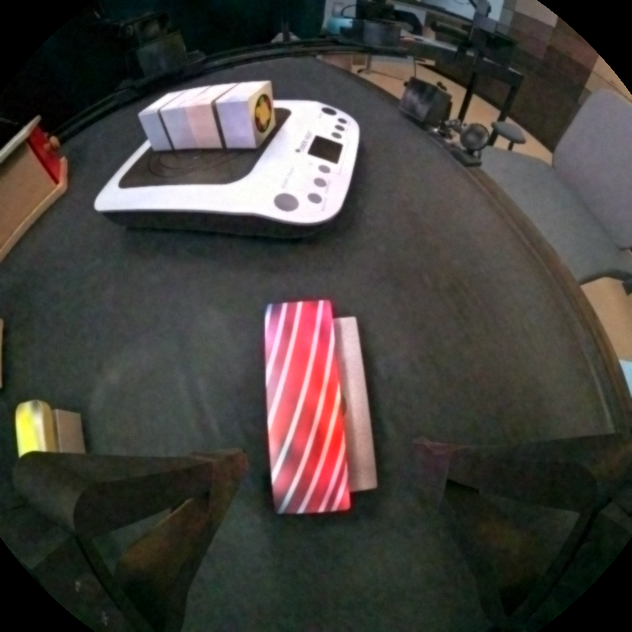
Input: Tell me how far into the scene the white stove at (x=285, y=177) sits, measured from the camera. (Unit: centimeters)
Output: 13.5 cm
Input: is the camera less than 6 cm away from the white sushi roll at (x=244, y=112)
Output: No
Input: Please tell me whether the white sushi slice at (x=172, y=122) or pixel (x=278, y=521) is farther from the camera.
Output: The white sushi slice at (x=172, y=122)
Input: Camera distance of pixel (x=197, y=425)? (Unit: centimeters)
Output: 11.4 cm
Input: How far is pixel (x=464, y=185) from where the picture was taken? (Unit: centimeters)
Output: 18.6 cm
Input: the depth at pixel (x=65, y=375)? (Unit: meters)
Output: 0.120 m
